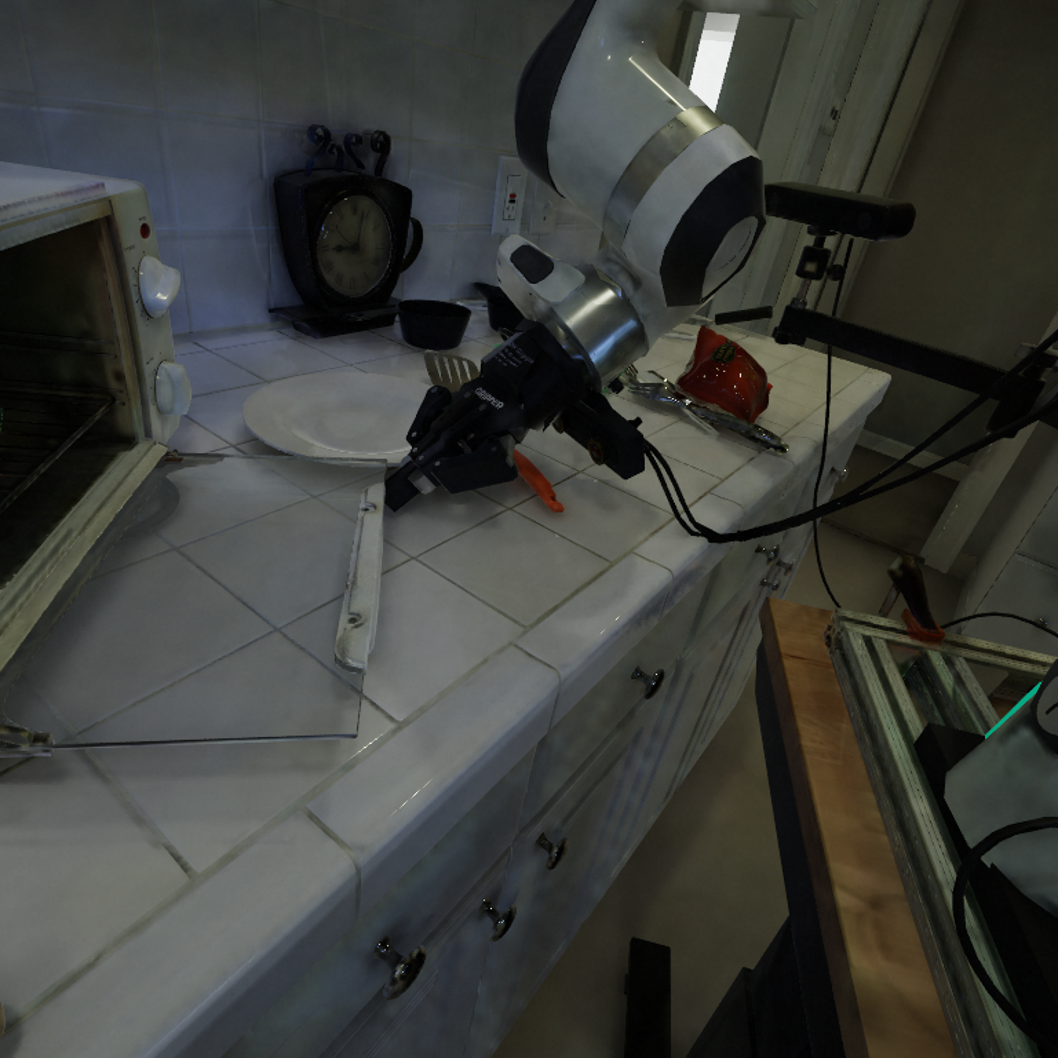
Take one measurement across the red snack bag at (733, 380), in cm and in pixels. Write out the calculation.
Actual size ≈ 11.2 cm
Opposite edges: (690, 359), (768, 398)
Size in the image = √((768 − 690)² + (398 − 359)²) = 87 px
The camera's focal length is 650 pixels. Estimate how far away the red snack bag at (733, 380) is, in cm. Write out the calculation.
Depth = focal length × actual size ÷ size in the image = 650 × 11.2 ÷ 87 = 83.7 cm
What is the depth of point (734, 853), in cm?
133.5
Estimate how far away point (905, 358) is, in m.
0.620
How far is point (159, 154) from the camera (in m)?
0.664
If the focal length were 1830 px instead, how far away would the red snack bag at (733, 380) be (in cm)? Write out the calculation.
Depth = focal length × actual size ÷ size in the image = 1830 × 11.2 ÷ 87 = 235.6 cm
